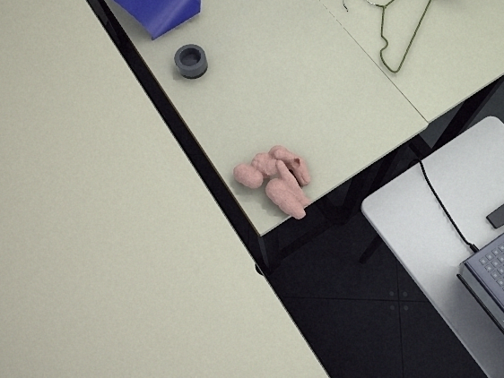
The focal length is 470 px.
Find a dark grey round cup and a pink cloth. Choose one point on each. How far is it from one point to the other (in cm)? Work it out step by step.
Dark grey round cup: at (195, 55), depth ≈ 99.0 cm
Pink cloth: at (275, 190), depth ≈ 83.8 cm
Offset in the image plane ≈ 31.9 cm
Depth offset = 99.0 - 83.8 = 15.2 cm
Total distance = √(offset in the image plane² + depth offset²) = √(31.9² + 15.2²) = 35.3 cm
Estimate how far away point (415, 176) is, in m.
1.082
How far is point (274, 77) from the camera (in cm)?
98.1
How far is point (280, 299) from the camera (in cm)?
149.0
